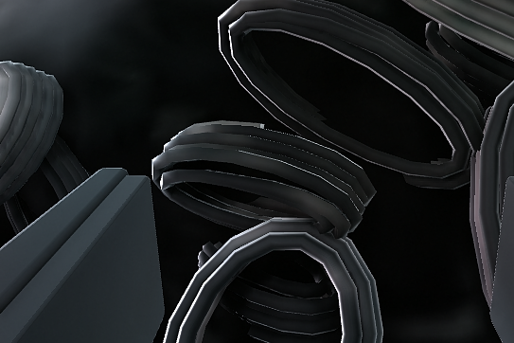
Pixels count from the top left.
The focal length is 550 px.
The gripper is lined up with point <44, 35> once it moves 8.7 cm to the left and 1.7 cm up.
The horizontal offset in the image from the tool tip to point <367, 29> is 0.9 cm to the right.
Judging by the wrist camera, the tool tip reaches alignment with point <367, 29> by moving up.
